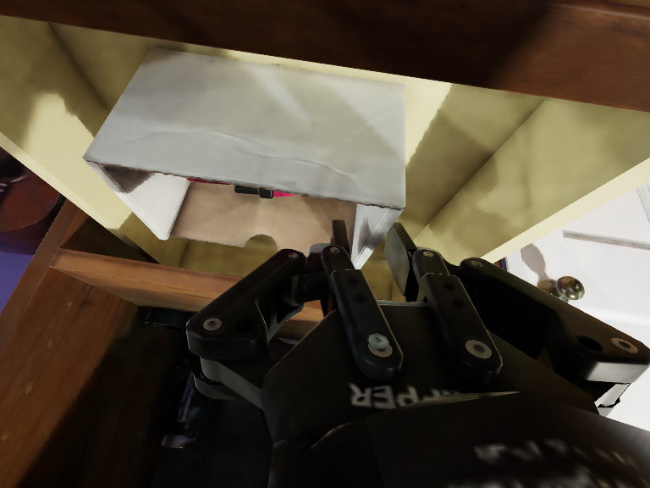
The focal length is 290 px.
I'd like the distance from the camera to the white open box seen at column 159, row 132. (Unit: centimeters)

12.9

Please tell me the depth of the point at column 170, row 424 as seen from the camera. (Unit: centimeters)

40.1

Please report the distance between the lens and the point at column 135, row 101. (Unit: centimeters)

13.6

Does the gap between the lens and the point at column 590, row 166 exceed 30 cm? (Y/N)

N

